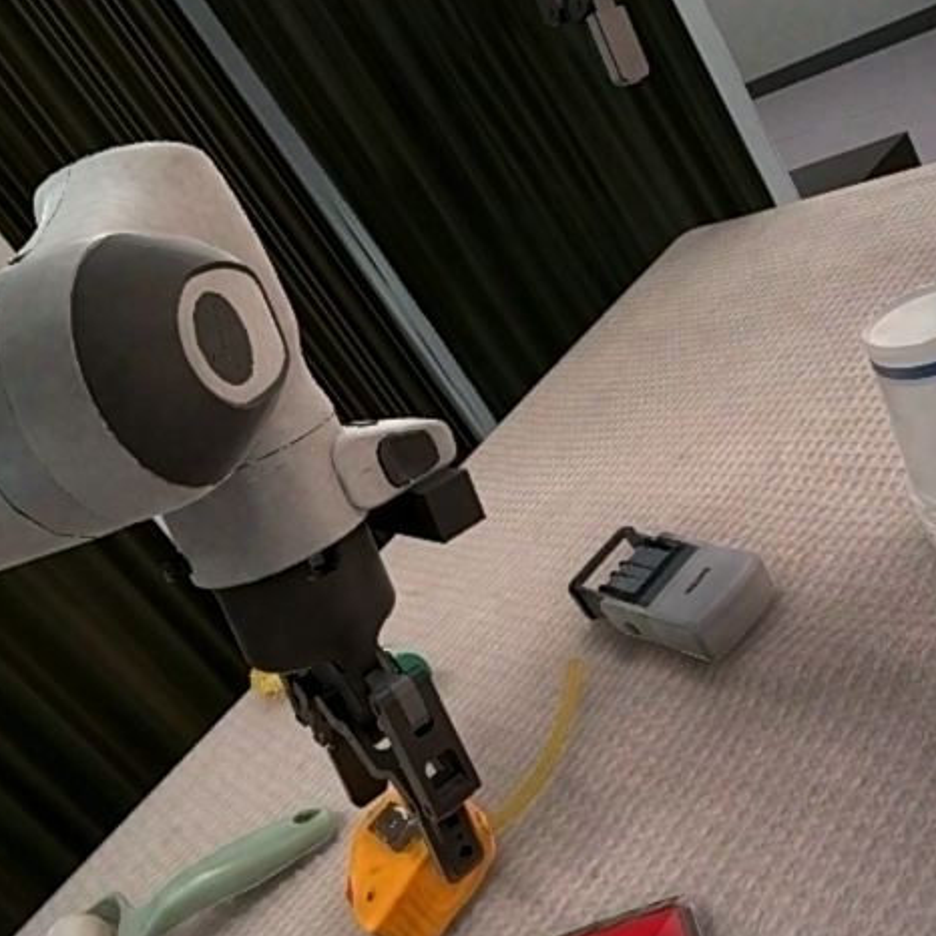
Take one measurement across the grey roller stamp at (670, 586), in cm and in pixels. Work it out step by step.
Actual size ≈ 6.4 cm
Opposite edges: (654, 640), (687, 536)
Apparent size = √((687 − 654)² + (640 − 536)²) = 109 px
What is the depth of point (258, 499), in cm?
36.5
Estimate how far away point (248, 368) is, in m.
0.31
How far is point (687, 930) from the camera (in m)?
0.35
